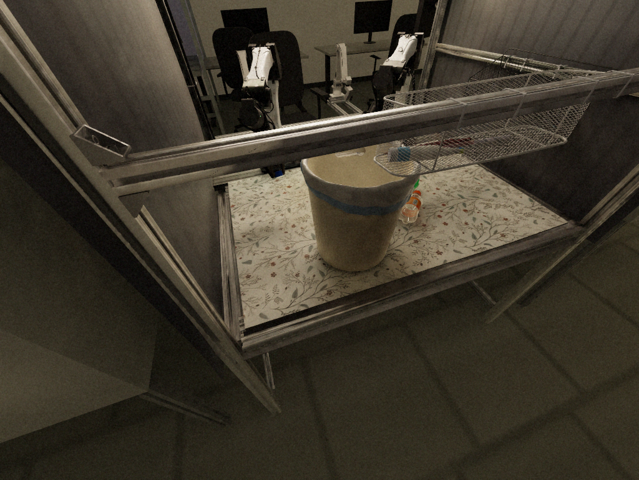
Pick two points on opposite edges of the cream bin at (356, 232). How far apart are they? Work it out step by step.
Actual size ≈ 21.4 cm
Edge pixels: (313, 226), (389, 242)
Size in the image = √((389 − 313)² + (242 − 226)²) = 78 px
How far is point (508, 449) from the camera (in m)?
0.983
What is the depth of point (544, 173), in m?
0.915
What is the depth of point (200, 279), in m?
0.540
